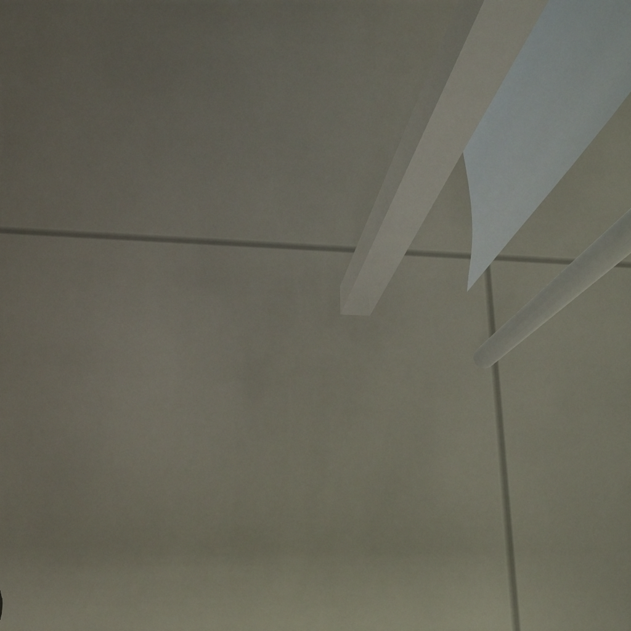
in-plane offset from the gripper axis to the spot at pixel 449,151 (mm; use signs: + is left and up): -76, -38
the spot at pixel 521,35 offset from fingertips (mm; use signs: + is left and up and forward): -95, 39, 320
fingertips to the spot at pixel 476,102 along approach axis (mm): 358
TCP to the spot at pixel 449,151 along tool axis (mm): 392
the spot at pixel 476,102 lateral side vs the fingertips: right
